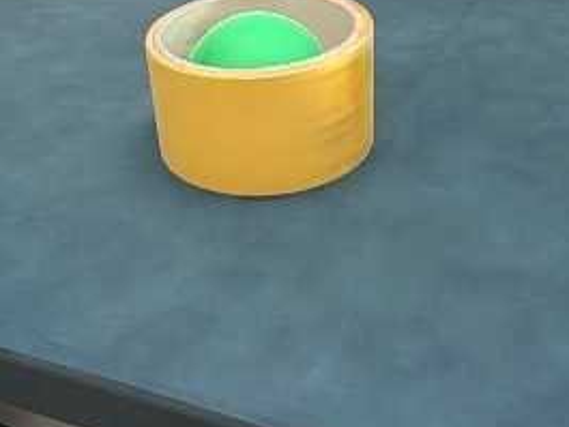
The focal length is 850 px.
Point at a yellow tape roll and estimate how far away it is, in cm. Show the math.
Position in the image: (331, 129)
Endpoints: (152, 91), (373, 91)
Apparent size = 373 − 152 = 221 px
Real size ≈ 8.5 cm
Depth = focal length × real size ÷ apparent size = 850 × 8.5 ÷ 221 = 32.7 cm
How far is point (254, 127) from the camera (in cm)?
31.0
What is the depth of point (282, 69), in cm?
30.2
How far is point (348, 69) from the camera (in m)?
0.310
